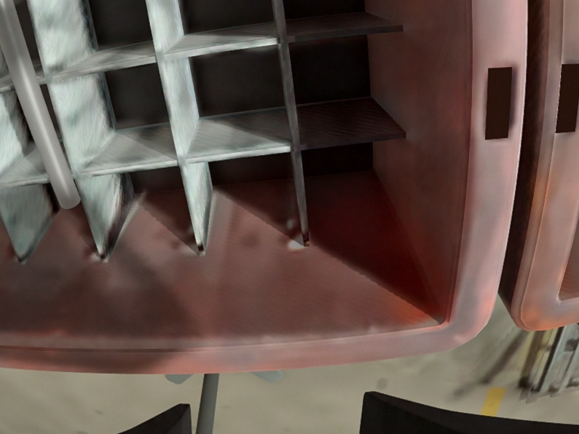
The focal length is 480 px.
The spot at (165,3) is on the left or the right of the end effector? -> Left
lateral offset of the spot at (38,309) from the gripper fingers? -> 9.8cm to the left
In the gripper's frame of reference, is the spot at (165,3) up or down from the jaws' axis, and how much? -> 12.5cm up
Tool frame: the spot at (258,128)'s up/down offset from the tool axis? -> 7.3cm up
Measured only along the gripper's pointing direction, how far away from the fingertips is the spot at (258,128)? -> 11.8cm
